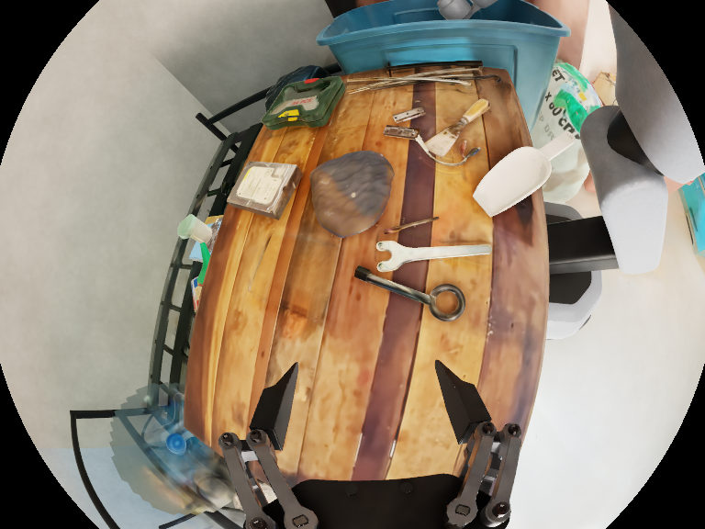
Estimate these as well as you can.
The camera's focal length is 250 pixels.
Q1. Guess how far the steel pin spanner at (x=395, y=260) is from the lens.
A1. approximately 14.0 inches

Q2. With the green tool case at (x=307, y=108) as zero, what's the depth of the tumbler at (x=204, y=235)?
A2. approximately 16.3 inches

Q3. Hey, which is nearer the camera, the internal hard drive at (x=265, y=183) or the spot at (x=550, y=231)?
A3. the internal hard drive at (x=265, y=183)

